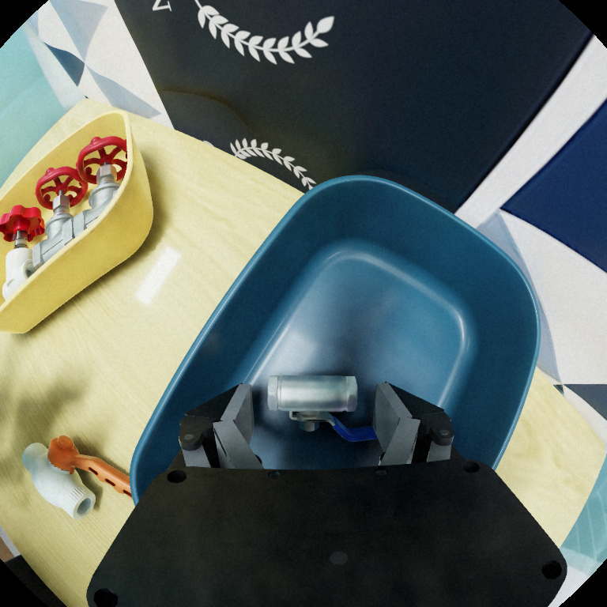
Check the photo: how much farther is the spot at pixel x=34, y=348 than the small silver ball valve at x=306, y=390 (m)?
0.029 meters
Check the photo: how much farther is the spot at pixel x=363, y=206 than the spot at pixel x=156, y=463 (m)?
0.044 meters
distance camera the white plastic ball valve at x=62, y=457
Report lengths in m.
0.129 meters
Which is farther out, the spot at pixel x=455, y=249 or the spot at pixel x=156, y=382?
The spot at pixel x=156, y=382
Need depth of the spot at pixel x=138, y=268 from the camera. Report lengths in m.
0.199 meters
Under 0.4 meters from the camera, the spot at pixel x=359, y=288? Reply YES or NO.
YES
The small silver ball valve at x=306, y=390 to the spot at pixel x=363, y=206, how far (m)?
0.116 meters
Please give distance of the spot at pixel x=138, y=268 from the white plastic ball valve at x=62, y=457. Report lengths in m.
0.172 meters
